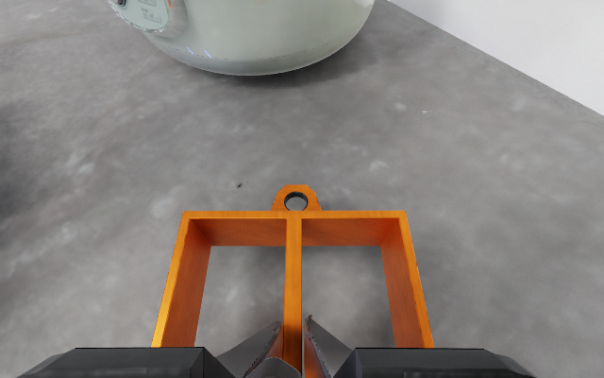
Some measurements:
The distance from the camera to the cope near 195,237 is 5 in.
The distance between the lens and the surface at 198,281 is 6 in.
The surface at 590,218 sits 8 in from the camera.
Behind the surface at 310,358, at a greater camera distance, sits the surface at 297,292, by 1 in.
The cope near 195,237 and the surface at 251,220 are 1 in apart.
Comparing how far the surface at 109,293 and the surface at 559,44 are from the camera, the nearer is the surface at 109,293.
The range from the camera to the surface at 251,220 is 5 in.
